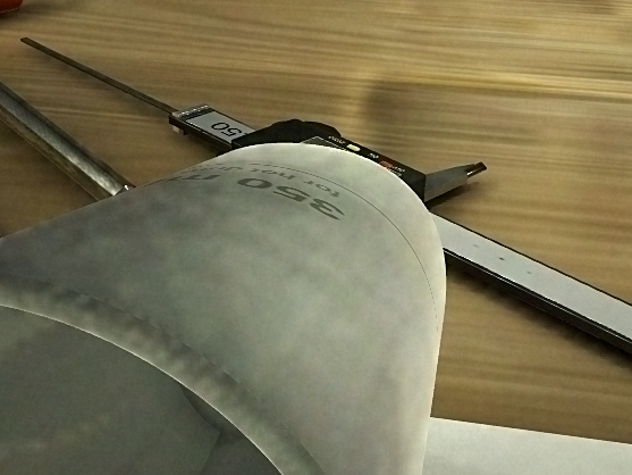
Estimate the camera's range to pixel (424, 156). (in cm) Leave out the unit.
37.8

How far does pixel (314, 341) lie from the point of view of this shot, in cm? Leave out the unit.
12.0

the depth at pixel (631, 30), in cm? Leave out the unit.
50.5

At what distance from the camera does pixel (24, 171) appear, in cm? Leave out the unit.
36.2

